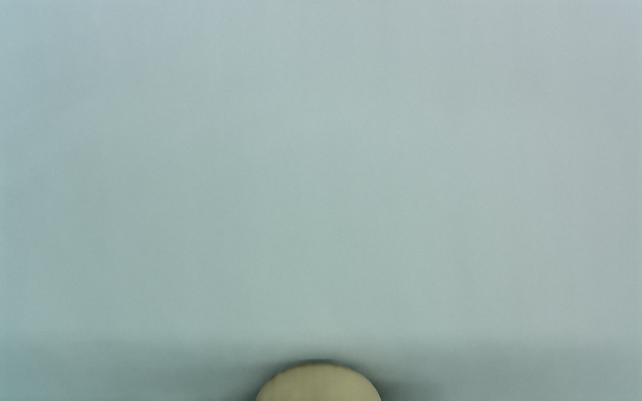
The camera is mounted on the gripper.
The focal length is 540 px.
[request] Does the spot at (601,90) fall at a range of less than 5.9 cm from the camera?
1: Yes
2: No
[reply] 2
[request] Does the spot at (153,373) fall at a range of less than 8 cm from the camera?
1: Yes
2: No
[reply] 2
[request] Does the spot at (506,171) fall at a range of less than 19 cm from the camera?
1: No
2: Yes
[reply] 2
